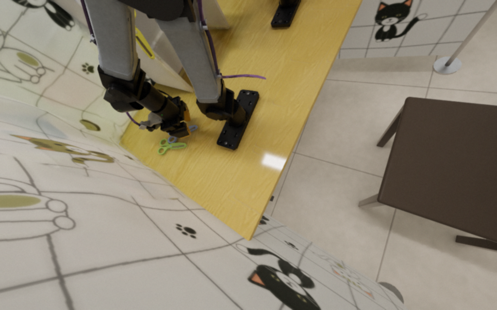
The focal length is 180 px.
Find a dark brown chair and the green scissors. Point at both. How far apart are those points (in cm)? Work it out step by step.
Dark brown chair: pixel (445, 149), depth ≈ 57.9 cm
Green scissors: pixel (172, 145), depth ≈ 63.6 cm
Difference in the image plane ≈ 91.4 cm
Depth difference = 63.6 - 57.9 = 5.7 cm
Distance = √(difference in the image plane² + depth difference²) = √(91.4² + 5.7²) = 91.6 cm
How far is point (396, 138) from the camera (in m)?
0.64
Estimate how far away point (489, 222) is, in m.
0.49
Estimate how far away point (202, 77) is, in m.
0.36
